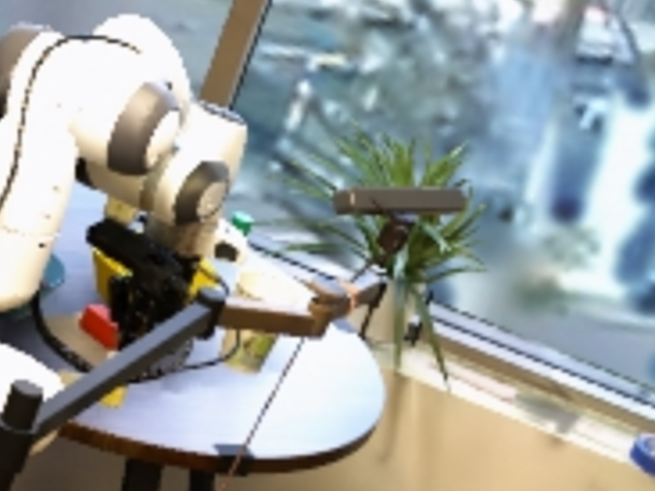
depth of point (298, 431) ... 12.6 feet.
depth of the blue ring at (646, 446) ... 15.4 feet.
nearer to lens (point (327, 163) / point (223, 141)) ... Point (223, 141).
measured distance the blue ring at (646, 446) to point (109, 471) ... 2.8 feet.
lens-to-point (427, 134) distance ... 15.4 feet.
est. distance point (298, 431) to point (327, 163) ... 2.6 feet.
